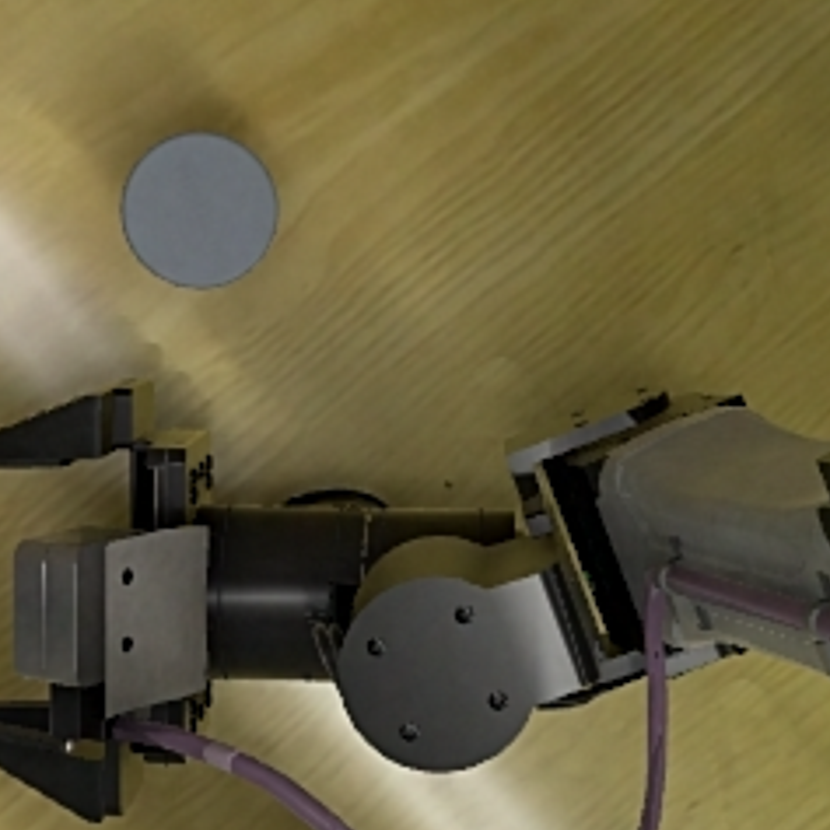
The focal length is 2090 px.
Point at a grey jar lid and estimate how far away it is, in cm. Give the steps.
Position in the image: (215, 197)
Edge pixels: (144, 154), (255, 266)
Size in the image = sqrt((255 - 144)**2 + (266 - 154)**2) = 158 px
True size ~ 5.0 cm
Depth = focal length * true size / size in the image = 2090 * 5.0 / 158 = 66.1 cm
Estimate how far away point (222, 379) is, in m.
0.763
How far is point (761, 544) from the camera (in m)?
0.521
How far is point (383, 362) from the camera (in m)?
0.766
